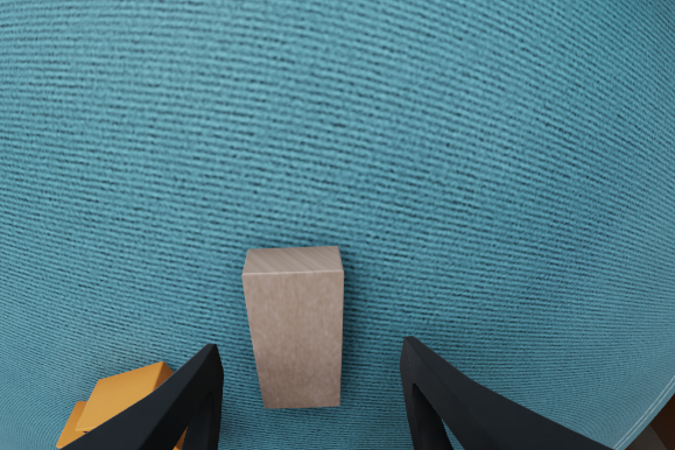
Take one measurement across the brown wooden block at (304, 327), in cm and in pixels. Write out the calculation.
Physical size ≈ 2.7 cm
Edge pixels: (249, 327), (342, 327)
Apparent size = 342 − 249 = 93 px
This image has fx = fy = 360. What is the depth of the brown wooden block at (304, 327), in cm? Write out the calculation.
Depth = focal length × physical size ÷ apparent size = 360 × 2.7 ÷ 93 = 10.5 cm
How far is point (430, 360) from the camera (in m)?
0.09
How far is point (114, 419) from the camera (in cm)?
5.8
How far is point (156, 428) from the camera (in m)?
0.06
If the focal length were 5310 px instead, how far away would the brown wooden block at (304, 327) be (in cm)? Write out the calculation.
Depth = focal length × physical size ÷ apparent size = 5310 × 2.7 ÷ 93 = 154.2 cm
